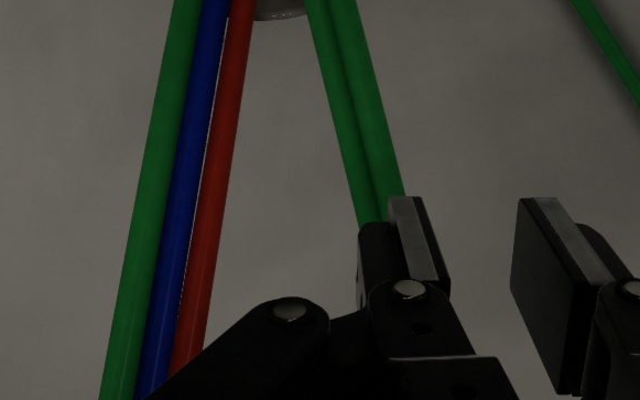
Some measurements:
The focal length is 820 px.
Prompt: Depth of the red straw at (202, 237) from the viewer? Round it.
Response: roughly 0.23 m

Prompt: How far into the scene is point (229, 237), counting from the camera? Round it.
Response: roughly 0.43 m

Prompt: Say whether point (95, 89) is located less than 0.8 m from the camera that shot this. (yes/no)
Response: yes

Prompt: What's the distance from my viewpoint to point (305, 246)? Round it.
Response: roughly 0.44 m

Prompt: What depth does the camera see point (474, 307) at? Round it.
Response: roughly 0.47 m

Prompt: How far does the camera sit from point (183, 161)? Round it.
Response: roughly 0.23 m

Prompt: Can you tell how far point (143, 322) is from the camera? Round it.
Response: roughly 0.21 m

